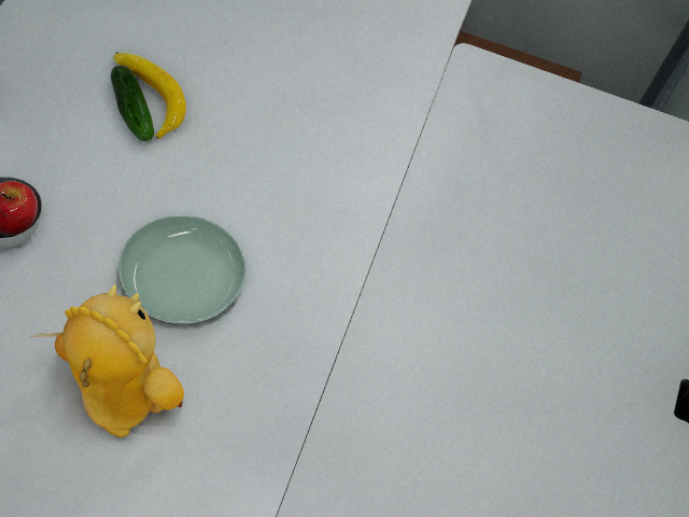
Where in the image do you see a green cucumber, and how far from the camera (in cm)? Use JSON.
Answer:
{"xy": [132, 113], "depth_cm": 190.8}

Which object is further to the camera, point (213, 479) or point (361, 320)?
point (361, 320)

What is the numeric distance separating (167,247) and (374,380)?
397 mm

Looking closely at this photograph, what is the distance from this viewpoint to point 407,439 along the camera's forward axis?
168.6 cm

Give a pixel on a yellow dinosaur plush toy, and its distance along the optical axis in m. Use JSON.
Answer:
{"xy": [112, 383], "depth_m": 1.486}

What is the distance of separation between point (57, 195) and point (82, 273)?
0.157 meters

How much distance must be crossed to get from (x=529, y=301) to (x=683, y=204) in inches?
15.44

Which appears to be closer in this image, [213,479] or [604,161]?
[213,479]

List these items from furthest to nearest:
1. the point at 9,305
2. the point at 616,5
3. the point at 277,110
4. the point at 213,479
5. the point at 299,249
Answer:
the point at 616,5
the point at 277,110
the point at 299,249
the point at 9,305
the point at 213,479

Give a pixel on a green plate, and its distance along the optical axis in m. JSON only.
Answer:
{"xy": [163, 259], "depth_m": 1.791}

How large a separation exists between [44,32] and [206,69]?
0.298 meters

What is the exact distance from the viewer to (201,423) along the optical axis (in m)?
1.647

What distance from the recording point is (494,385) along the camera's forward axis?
69.40 inches

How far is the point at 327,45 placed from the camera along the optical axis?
211.4 centimetres

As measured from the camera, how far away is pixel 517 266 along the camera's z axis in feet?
6.226

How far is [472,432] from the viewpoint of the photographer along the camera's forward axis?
5.611 ft

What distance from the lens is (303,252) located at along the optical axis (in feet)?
6.048

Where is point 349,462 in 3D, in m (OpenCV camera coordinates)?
(0.007, 0.300, 1.651)

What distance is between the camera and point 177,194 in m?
1.871

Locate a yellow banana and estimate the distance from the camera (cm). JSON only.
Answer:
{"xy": [158, 83], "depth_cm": 196.2}

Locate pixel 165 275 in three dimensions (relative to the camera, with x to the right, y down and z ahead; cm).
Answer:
(-28.4, 2.6, 177.5)
